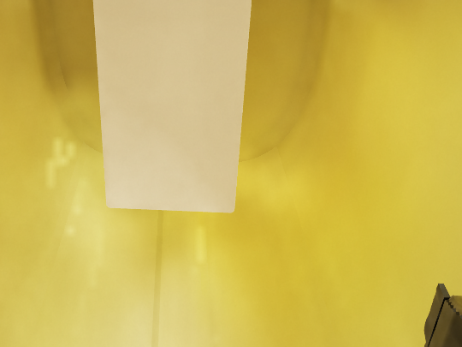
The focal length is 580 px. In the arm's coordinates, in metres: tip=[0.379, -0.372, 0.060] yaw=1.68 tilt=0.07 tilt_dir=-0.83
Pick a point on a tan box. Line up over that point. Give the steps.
Tan box: pixel (168, 92)
Where the gripper would land: (190, 35)
Offset right in the image ~ -0.008 m
Offset up in the image ~ -0.022 m
Image right, in the arm's axes = (cos(yaw), sin(yaw)) = (cos(1.68), sin(1.68)) = (-0.109, 0.994)
Image up, in the arm's axes = (-sin(yaw), cos(yaw)) = (-0.994, -0.109)
Move = offset right * image right + offset up * image up = -0.008 * (-0.109, 0.994) + (-0.022) * (-0.994, -0.109) = (0.023, -0.006) m
Target = tip + move = (0.379, -0.372) + (0.023, -0.006) = (0.402, -0.378) m
Length of the move = sqrt(0.023**2 + (-0.006)**2) = 0.024 m
Lined up to begin with (within 0.02 m)? 0.024 >= 0.02, so no
